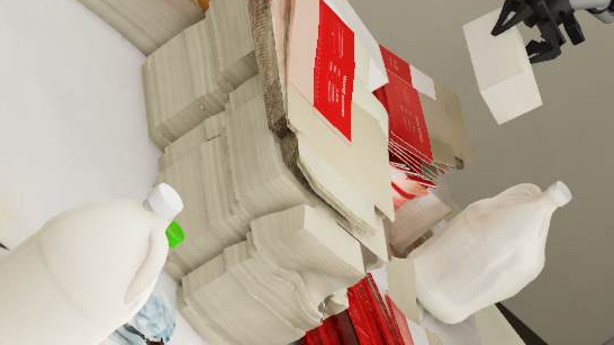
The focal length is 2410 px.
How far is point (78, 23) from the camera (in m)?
3.76
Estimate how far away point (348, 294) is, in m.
3.64
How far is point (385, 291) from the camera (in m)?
3.96
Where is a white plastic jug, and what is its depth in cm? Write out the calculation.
Location: (494, 271)
Edge pixels: (422, 305), (553, 200)
Size in pixels = √((553 − 422)² + (305 − 200)²) = 168 px
Actual size ≈ 28.5 cm
Distance from the camera = focal length × actual size / size in pixels = 2410 × 28.5 / 168 = 408.8 cm
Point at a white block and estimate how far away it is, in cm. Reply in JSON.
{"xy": [495, 81], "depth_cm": 406.3}
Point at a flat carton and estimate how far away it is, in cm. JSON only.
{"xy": [431, 130], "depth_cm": 414.6}
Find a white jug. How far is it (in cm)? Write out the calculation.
Location: (73, 300)
Edge pixels: (39, 228), (117, 328)
Size in pixels = √((117 − 39)² + (328 − 228)²) = 127 px
Actual size ≈ 15.2 cm
Distance from the camera = focal length × actual size / size in pixels = 2410 × 15.2 / 127 = 288.4 cm
